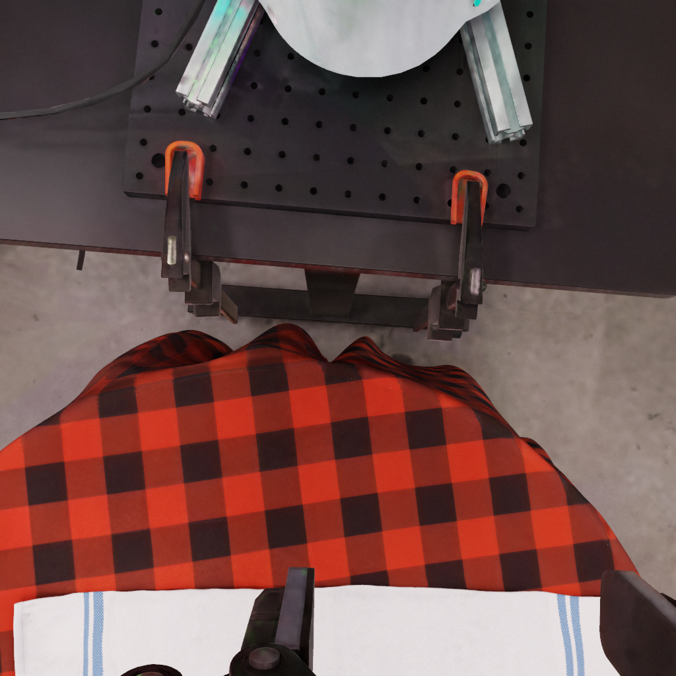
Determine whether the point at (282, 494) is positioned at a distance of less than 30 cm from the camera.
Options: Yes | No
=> No
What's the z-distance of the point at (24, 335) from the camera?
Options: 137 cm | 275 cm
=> 137 cm
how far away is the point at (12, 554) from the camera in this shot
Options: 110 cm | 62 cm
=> 62 cm
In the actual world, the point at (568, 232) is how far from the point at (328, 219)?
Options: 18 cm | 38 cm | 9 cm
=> 18 cm
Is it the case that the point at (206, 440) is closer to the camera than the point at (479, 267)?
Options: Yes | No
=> No
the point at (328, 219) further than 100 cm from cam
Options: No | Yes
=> No
